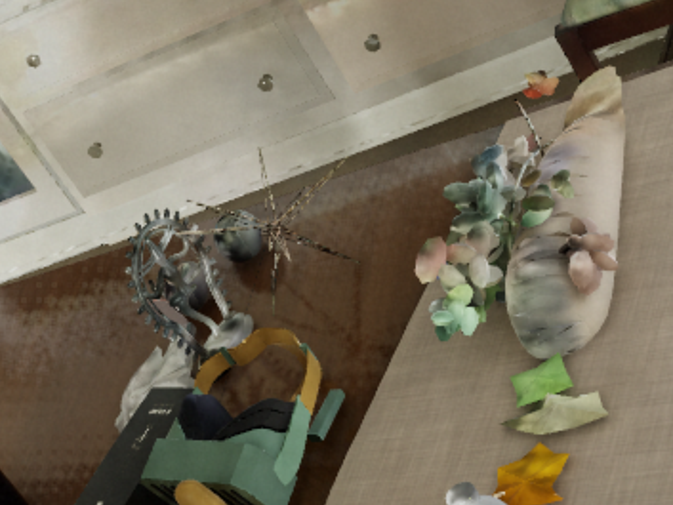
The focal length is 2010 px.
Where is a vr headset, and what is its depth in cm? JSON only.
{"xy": [225, 454], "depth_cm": 222.1}
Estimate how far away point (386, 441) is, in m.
2.25
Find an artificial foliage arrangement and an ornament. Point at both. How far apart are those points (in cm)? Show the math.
Artificial foliage arrangement: pixel (567, 262), depth ~ 221.1 cm
Ornament: pixel (233, 336), depth ~ 252.3 cm
Gap in the image plane ~ 38.3 cm
Depth gap = 252.3 - 221.1 = 31.2 cm
Straight-line distance = sqrt(gap in the image plane**2 + depth gap**2) = sqrt(38.3**2 + 31.2**2) = 49.4 cm
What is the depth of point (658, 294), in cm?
219.4
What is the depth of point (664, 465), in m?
1.99
